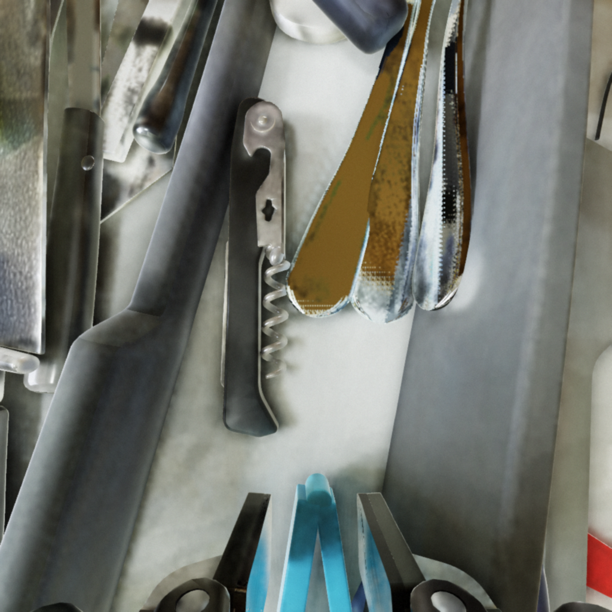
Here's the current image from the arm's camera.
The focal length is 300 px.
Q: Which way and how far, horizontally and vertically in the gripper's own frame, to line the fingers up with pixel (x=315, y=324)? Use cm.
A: right by 0.1 centimeters, then up by 6.2 centimeters
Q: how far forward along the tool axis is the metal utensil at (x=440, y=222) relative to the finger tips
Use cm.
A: 0.6 centimeters
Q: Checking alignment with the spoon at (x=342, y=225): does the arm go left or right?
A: right
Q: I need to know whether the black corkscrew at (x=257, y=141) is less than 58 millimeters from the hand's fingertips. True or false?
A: false
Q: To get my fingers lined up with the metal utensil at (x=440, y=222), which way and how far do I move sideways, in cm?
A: right by 4.6 centimeters
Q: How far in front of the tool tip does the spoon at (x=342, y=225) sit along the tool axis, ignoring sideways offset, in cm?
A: 1.3 centimeters
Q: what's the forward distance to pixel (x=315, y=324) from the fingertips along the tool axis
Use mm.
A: 19 millimeters
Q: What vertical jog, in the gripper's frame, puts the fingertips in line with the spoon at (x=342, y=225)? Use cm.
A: up by 10.0 centimeters
